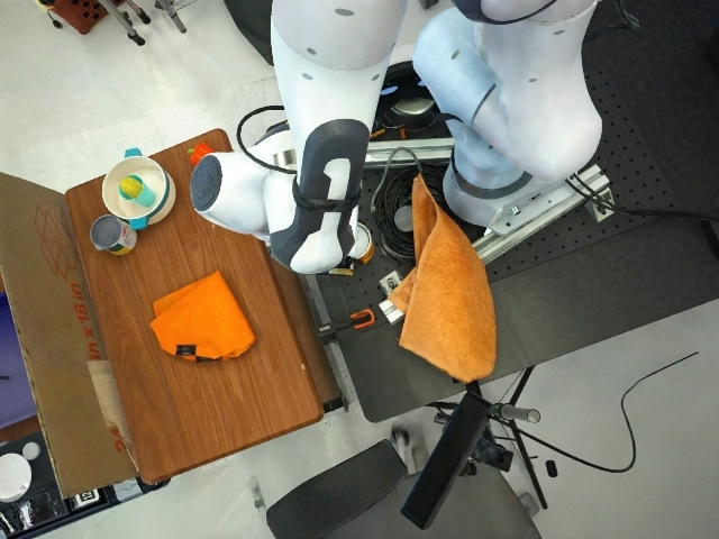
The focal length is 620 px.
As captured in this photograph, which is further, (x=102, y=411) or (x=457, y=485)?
(x=457, y=485)

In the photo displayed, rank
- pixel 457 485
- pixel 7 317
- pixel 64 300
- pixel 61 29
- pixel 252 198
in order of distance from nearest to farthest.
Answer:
pixel 252 198 < pixel 64 300 < pixel 457 485 < pixel 7 317 < pixel 61 29

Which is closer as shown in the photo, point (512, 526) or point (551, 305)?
point (551, 305)

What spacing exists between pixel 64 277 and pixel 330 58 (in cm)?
89.0

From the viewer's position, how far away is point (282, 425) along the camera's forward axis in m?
1.099

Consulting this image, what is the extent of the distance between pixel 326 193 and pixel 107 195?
0.720 m

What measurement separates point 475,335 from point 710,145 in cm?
55.5

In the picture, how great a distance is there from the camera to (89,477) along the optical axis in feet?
3.354

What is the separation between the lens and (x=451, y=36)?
2.364 feet

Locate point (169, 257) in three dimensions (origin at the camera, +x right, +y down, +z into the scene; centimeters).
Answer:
(-36.4, -2.3, 118.8)

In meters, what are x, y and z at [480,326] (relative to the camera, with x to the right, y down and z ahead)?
(0.201, 0.095, 1.038)

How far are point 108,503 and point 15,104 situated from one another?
161.7 cm

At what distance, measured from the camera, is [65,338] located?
1.115 m

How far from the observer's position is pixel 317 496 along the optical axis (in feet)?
3.418

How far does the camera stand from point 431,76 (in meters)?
0.747

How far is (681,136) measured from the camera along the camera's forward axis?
112.5 cm

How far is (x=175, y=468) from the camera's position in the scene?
1.106 meters
